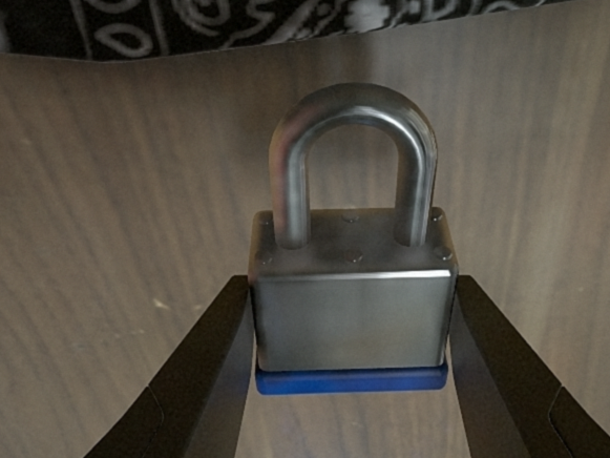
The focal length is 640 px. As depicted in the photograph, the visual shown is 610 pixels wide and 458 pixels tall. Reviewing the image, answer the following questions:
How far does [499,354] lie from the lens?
0.358ft

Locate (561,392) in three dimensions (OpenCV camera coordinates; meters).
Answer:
(0.041, 0.026, 0.101)

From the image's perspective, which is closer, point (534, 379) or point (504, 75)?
point (534, 379)

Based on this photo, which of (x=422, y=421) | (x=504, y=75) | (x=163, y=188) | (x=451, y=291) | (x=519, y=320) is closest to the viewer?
(x=451, y=291)

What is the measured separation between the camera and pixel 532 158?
0.18 meters

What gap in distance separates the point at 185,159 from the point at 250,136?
2.0 centimetres

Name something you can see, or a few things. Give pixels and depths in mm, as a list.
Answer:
- padlock [398, 270]: 118 mm

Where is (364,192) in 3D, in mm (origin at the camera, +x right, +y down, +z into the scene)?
(17, -11, 184)

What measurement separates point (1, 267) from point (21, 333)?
3.2cm

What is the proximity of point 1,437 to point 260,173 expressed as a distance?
0.563 ft

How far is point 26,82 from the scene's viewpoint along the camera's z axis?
0.16 meters

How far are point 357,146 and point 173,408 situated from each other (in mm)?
95

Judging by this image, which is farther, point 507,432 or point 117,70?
point 117,70

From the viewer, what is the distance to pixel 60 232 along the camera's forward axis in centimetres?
19.4

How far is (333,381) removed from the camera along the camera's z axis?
0.14 meters

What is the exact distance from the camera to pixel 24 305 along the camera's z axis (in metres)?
0.21

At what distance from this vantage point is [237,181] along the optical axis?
0.595ft

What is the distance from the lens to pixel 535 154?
0.17 metres
